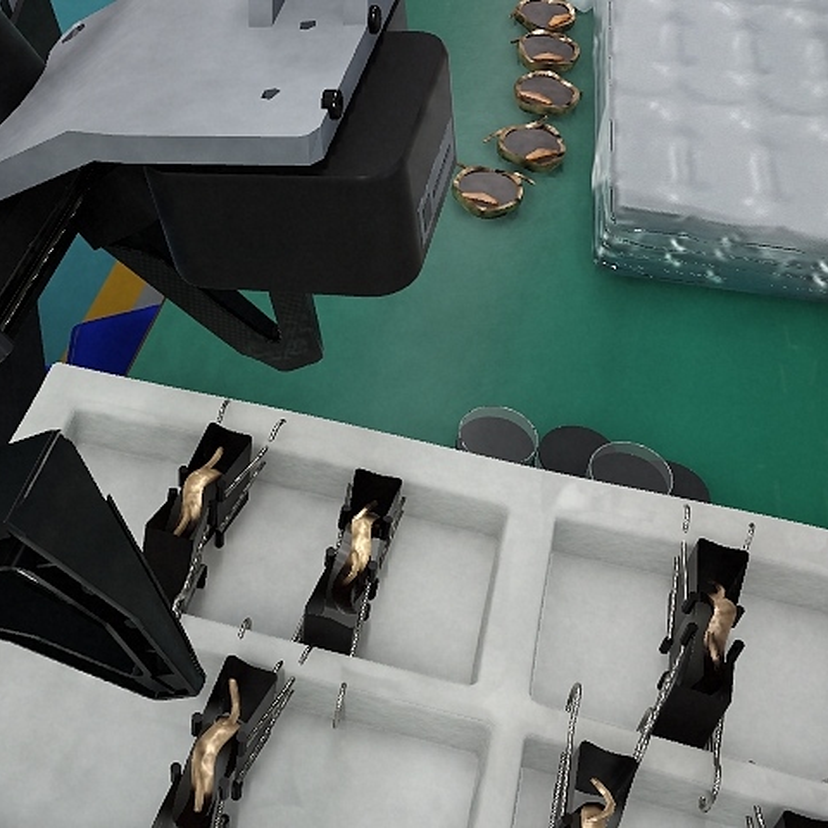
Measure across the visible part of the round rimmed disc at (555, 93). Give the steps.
Actual size ≈ 4.5 cm
Edges: (514, 93), (583, 93)
Apparent size = 583 − 514 = 69 px
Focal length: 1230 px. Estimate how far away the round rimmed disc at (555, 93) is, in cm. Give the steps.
Distance from the camera = focal length × actual size ÷ apparent size = 1230 × 4.5 ÷ 69 = 80.2 cm
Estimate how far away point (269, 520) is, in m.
0.551
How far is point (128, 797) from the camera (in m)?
0.464
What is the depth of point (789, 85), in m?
0.775
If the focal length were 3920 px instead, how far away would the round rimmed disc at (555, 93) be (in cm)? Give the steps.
Distance from the camera = focal length × actual size ÷ apparent size = 3920 × 4.5 ÷ 69 = 255.7 cm
